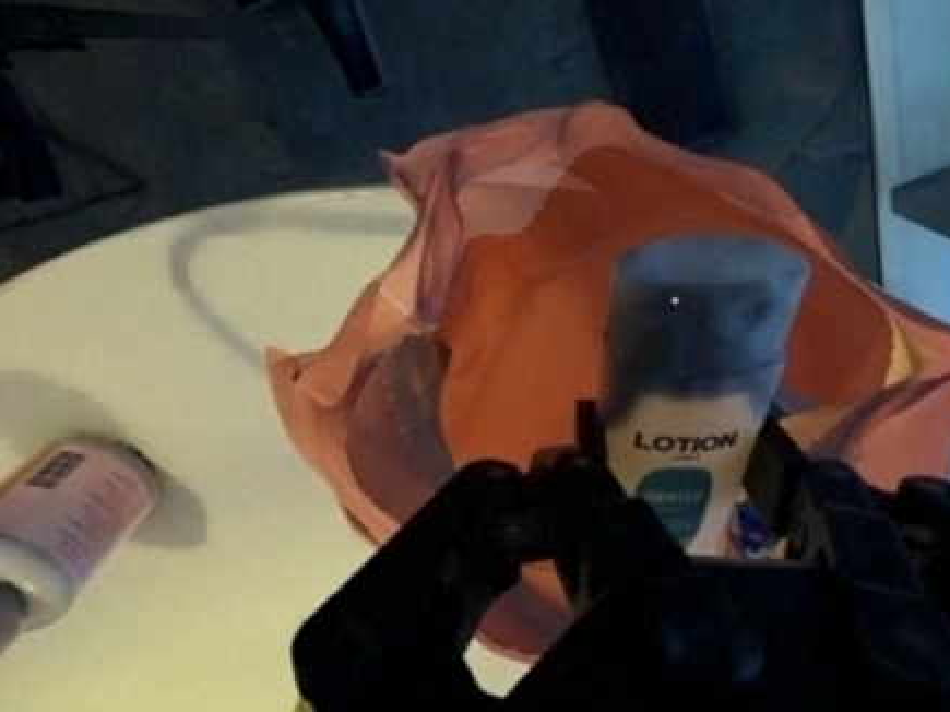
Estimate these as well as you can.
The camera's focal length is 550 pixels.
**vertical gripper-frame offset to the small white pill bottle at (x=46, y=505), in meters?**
Down 0.058 meters.

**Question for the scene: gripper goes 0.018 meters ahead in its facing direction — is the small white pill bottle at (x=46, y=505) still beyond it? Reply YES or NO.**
YES.

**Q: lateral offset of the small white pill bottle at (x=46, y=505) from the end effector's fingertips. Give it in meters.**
Left 0.252 meters.

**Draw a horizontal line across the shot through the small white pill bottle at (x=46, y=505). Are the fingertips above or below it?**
Above.

